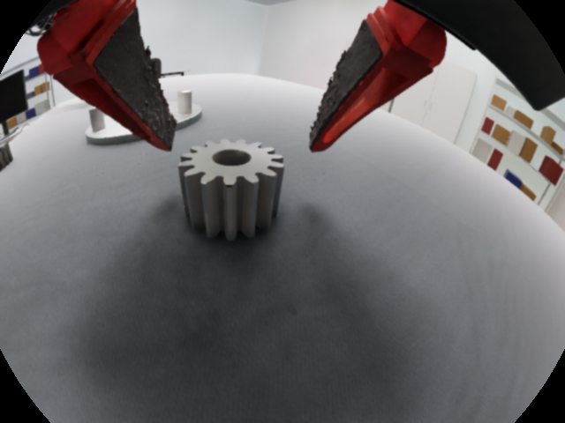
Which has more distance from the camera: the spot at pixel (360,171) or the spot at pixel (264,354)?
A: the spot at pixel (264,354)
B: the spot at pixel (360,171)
B: the spot at pixel (360,171)
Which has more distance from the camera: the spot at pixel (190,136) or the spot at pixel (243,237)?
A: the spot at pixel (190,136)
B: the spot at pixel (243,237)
A: the spot at pixel (190,136)
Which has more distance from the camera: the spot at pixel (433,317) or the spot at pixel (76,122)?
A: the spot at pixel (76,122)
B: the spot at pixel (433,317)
A: the spot at pixel (76,122)
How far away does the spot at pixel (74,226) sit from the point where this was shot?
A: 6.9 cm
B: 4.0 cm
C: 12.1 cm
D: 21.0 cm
A: 6.9 cm
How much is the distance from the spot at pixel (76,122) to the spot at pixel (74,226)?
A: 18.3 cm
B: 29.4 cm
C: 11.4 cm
B: 29.4 cm
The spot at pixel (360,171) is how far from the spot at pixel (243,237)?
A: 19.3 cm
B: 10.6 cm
B: 10.6 cm
